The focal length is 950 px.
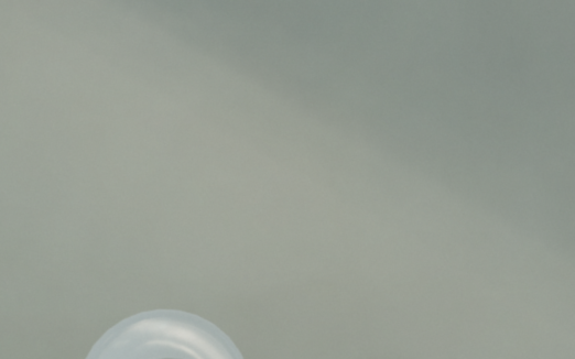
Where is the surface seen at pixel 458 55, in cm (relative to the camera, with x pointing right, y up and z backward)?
(2.8, 2.1, -16.4)

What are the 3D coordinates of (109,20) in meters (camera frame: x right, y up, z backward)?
(-0.030, 0.027, -0.161)

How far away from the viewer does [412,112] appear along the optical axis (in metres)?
0.159

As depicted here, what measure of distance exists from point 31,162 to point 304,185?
0.144ft

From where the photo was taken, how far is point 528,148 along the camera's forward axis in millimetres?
159

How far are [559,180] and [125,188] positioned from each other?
0.069m

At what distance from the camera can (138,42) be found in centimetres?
16.0

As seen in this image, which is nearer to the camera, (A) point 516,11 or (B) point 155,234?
(B) point 155,234

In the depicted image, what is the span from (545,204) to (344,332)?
39 millimetres

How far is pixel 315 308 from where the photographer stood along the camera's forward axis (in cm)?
14.5

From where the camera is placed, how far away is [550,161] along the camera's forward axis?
158mm

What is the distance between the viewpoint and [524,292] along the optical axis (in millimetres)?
149

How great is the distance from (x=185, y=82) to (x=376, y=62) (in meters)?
0.032

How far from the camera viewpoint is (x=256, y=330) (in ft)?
0.469

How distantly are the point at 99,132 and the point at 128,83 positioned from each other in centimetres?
1.0

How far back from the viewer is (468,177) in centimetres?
15.6

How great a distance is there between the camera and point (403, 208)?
153mm

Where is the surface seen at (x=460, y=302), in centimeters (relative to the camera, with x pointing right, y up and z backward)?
(2.6, -1.9, -14.8)

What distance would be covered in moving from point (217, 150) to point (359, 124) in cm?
2.4
